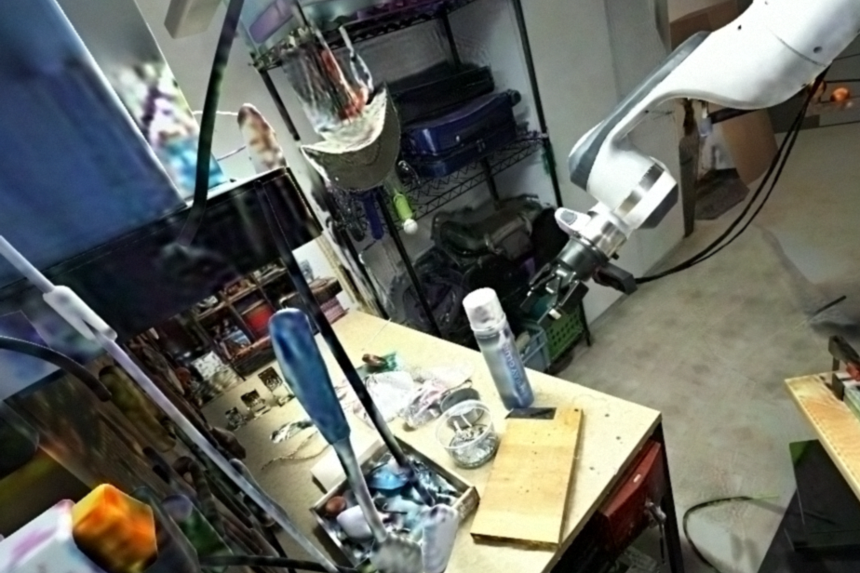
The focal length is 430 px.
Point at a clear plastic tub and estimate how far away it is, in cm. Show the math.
Location: (474, 451)
Edges: (447, 453), (492, 411)
Size in pixels = √((492 − 447)² + (453 − 411)²) = 62 px
Actual size ≈ 10.9 cm
Distance from the camera = focal length × actual size ÷ size in pixels = 430 × 10.9 ÷ 62 = 75.6 cm
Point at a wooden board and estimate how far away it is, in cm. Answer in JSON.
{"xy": [533, 499], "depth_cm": 66.8}
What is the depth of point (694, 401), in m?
1.907
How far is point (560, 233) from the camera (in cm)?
212.2
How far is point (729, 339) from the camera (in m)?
2.150
